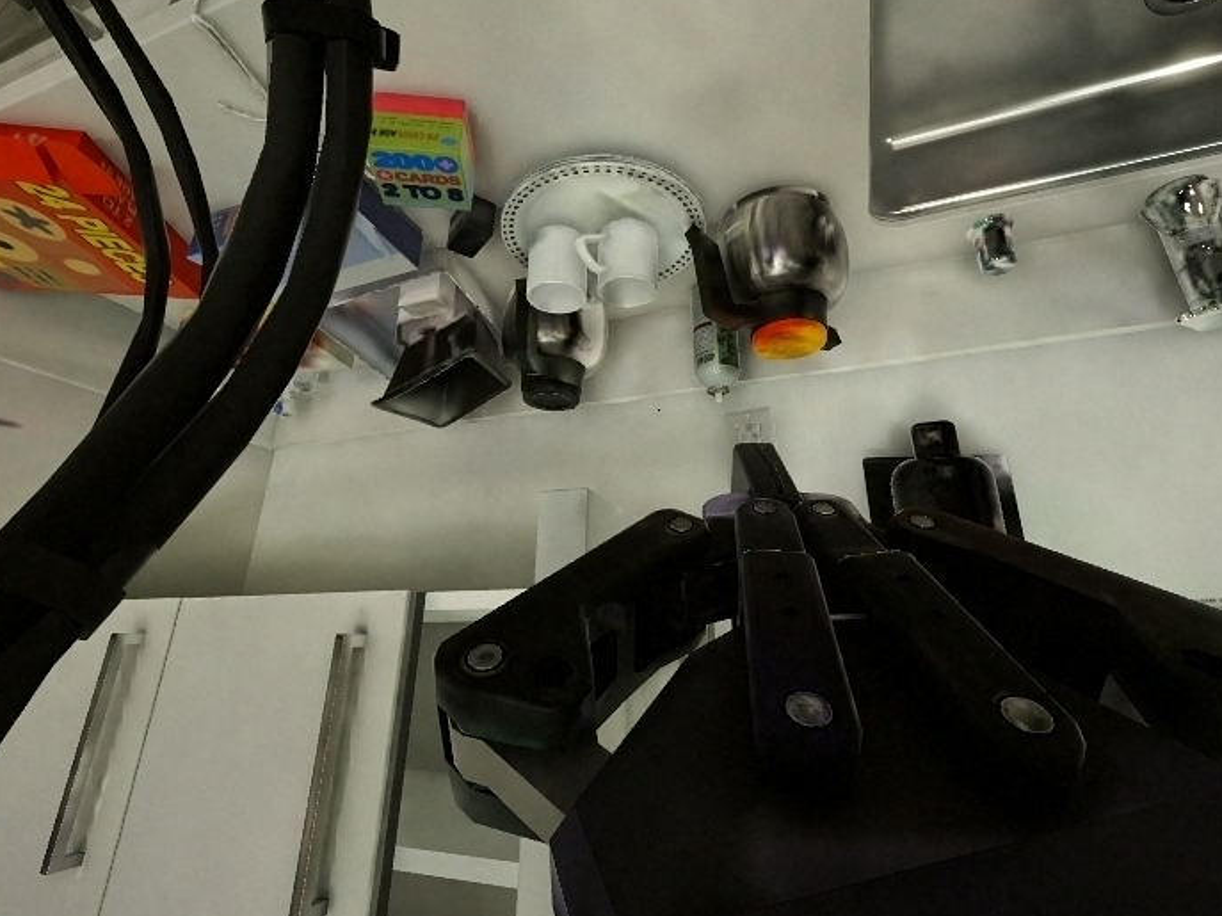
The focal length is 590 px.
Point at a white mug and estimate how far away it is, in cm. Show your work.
Position in the image: (630, 281)
Opposite edges: (608, 224), (644, 303)
Size in pixels = sqrt((644 - 608)^2 + (303 - 224)^2) = 87 px
Real size ≈ 10.9 cm
Depth = focal length * real size / size in pixels = 590 * 10.9 / 87 = 73.9 cm
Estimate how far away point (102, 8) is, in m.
0.067
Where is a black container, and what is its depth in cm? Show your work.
Position in the image: (433, 369)
Opposite edges: (385, 410), (497, 343)
Size in pixels = sqrt((497 - 385)^2 + (410 - 343)^2) = 131 px
Real size ≈ 20.3 cm
Depth = focal length * real size / size in pixels = 590 * 20.3 / 131 = 91.4 cm
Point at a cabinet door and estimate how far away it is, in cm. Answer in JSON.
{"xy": [207, 808], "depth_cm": 60.9}
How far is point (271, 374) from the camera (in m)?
0.062
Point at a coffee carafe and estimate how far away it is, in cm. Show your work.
Position in the image: (771, 281)
Opposite edges: (692, 255), (848, 271)
Size in pixels = sqrt((848 - 692)^2 + (271 - 255)^2) = 157 px
Real size ≈ 18.8 cm
Depth = focal length * real size / size in pixels = 590 * 18.8 / 157 = 70.6 cm
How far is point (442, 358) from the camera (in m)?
0.872
